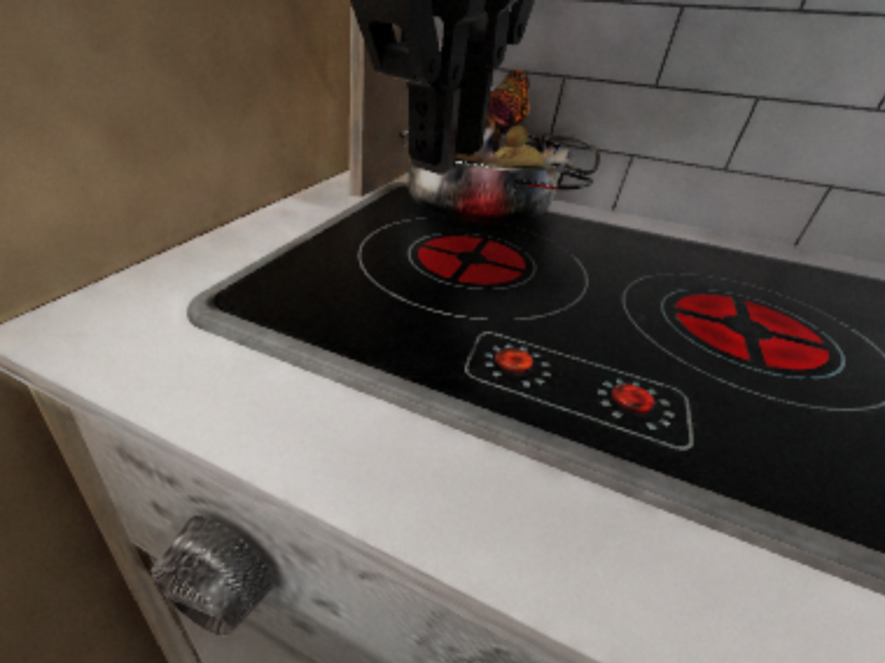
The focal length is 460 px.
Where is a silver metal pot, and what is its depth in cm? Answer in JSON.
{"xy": [507, 183], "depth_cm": 23.5}
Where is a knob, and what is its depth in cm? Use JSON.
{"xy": [204, 549], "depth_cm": 15.0}
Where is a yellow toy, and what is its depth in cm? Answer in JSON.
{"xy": [512, 150], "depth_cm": 24.0}
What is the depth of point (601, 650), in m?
0.09
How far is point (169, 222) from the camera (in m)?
0.22
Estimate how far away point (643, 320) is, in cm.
18.1
